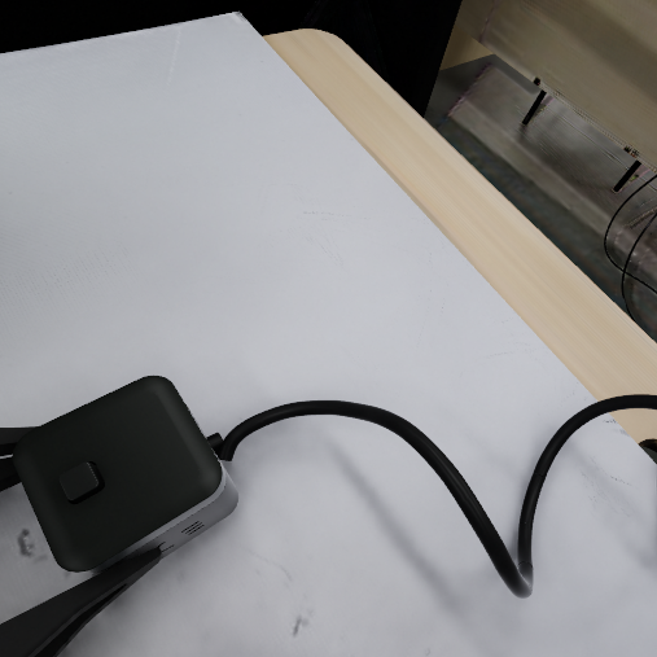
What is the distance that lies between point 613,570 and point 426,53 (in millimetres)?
1414

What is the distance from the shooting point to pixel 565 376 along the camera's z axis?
0.874 feet

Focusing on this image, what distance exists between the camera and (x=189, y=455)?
0.576 ft

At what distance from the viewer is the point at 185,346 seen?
268 millimetres

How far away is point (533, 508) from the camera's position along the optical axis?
21.3 cm

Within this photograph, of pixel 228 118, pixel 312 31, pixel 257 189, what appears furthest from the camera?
pixel 312 31

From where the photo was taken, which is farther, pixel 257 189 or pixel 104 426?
pixel 257 189

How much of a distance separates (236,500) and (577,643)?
18.7 centimetres

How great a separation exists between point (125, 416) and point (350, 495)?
11.6cm

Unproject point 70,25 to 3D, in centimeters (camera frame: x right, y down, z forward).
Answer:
(-59.5, -72.0, 124.4)

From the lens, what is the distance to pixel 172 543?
193 millimetres

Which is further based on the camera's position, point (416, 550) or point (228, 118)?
point (228, 118)

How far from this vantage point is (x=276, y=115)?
38.8 cm

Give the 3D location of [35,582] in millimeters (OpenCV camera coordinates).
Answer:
(-126, 117, 201)

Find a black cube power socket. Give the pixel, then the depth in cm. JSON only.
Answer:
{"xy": [166, 490], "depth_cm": 16.8}

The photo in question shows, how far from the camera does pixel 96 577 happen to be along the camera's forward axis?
16.2 centimetres

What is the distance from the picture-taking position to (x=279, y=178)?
349mm
